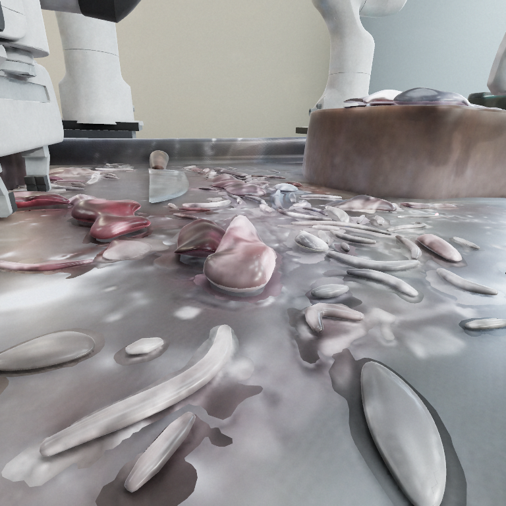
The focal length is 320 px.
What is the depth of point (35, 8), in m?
0.24
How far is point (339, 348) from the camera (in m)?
0.12
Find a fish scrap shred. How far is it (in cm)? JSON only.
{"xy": [313, 332], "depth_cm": 12.3}
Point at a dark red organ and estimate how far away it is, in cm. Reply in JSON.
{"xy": [104, 222], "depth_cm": 21.2}
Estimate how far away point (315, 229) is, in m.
0.25
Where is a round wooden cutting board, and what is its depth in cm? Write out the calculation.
Position in the image: (373, 148)
Edges: (403, 104), (403, 198)
Span in the image = 198 − 104 = 94 px
Real span ≈ 10.3 cm
Distance from the camera = focal length × real span / span in the image = 320 × 10.3 / 94 = 35.1 cm
